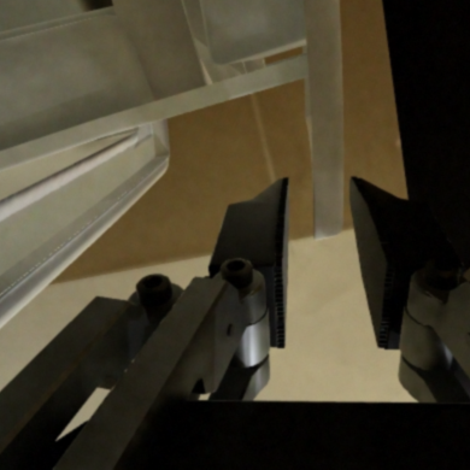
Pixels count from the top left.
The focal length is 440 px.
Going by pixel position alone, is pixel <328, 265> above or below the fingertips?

below

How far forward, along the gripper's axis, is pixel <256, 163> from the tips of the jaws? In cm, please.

~27.4 centimeters

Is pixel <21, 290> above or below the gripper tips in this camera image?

below

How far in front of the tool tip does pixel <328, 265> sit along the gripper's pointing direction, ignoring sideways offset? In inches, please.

~10.3 inches

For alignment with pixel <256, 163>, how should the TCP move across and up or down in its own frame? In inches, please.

1.8 inches left; 3.6 inches down

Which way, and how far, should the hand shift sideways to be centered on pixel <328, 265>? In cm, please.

3.0 centimeters right

